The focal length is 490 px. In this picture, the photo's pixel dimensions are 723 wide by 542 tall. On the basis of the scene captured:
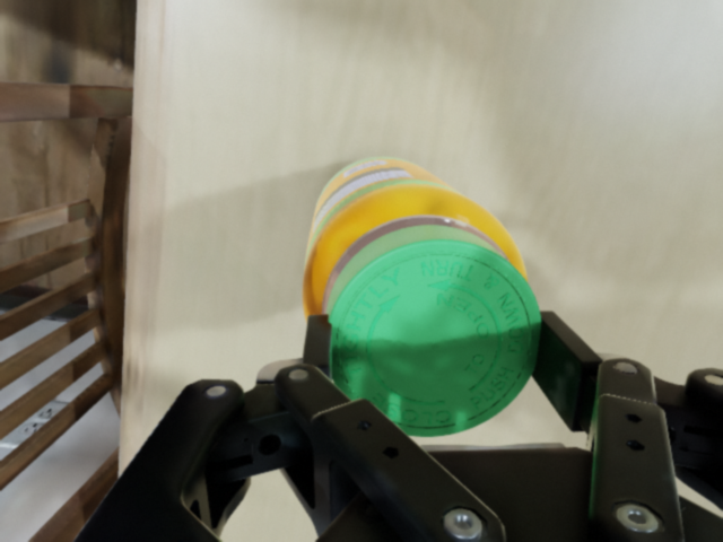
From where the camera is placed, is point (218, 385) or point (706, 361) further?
point (706, 361)

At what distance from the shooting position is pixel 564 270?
35.9 cm

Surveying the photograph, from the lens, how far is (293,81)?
1.028 ft

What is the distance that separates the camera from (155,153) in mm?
325

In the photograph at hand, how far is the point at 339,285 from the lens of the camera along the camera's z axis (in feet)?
0.517

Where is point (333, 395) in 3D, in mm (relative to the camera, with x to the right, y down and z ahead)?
(-6, 27, 108)

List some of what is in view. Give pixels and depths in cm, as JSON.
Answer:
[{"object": "green jar lid", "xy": [447, 309], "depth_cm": 15.2}]

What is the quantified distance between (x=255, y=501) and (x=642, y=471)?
1.316 feet

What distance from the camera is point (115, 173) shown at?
0.553 meters

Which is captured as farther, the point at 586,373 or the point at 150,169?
the point at 150,169

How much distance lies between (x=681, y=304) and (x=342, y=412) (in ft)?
1.211

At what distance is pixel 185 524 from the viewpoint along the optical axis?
0.075 m

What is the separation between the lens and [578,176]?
0.338 m

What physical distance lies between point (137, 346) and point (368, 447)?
0.333 metres

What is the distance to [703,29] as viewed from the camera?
310 millimetres

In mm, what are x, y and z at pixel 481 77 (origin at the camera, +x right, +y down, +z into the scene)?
(77, -125, 315)

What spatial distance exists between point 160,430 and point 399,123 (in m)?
0.269

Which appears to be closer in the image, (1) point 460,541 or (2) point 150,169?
(1) point 460,541
